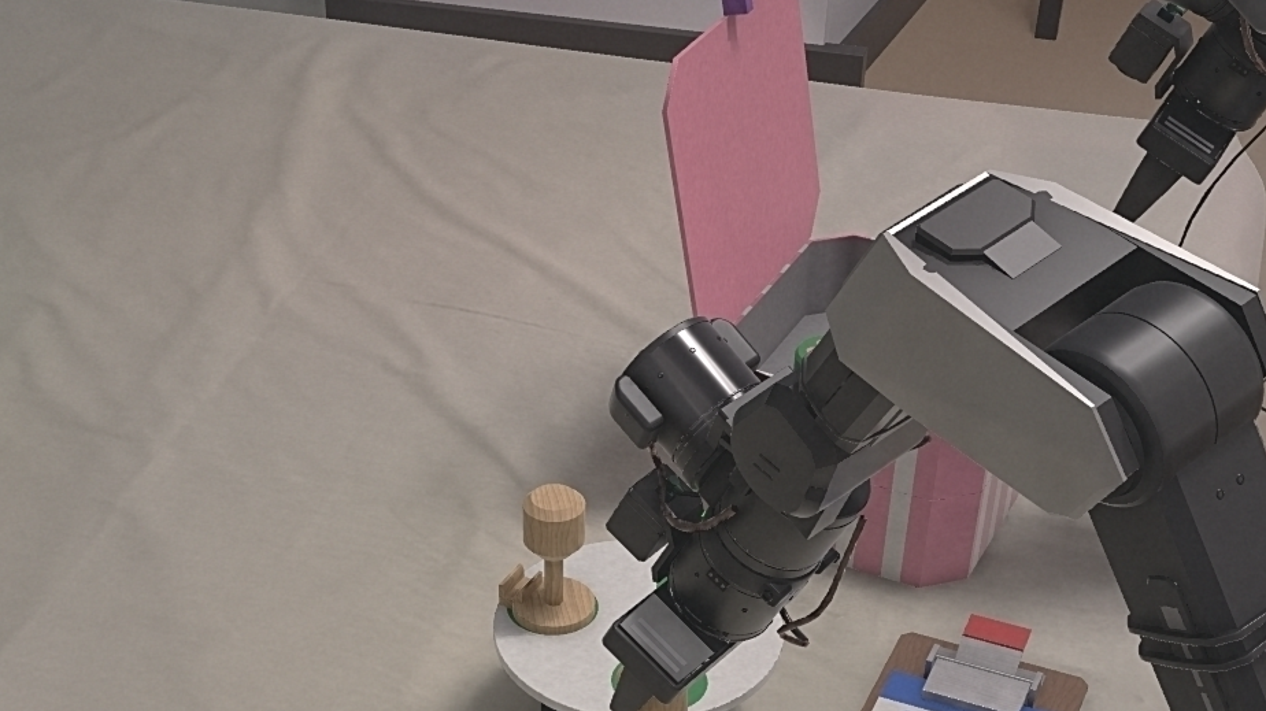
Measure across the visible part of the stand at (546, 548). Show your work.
Actual size ≈ 9.4 cm
Endpoints: (546, 484), (546, 634)
Size in pixels = 634 - 484 = 150 px
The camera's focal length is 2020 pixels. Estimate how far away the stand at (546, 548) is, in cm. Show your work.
Distance from the camera = focal length × actual size / size in pixels = 2020 × 9.4 / 150 = 126.6 cm
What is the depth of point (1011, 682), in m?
1.299
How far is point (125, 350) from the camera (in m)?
1.690
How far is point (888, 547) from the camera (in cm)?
140.2
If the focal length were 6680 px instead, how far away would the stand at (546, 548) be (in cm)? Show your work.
Distance from the camera = focal length × actual size / size in pixels = 6680 × 9.4 / 150 = 418.6 cm
